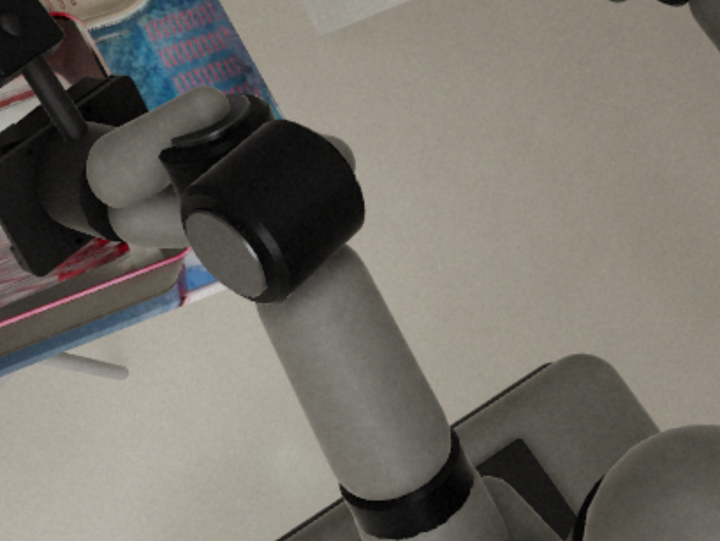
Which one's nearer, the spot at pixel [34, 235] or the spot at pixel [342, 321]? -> The spot at pixel [342, 321].
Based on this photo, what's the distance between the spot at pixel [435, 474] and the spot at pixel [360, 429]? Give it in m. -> 0.050 m.
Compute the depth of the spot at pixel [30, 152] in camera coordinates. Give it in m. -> 0.653 m.
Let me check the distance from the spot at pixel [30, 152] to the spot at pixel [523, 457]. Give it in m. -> 0.600 m.
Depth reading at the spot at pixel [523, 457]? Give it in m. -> 1.119 m.
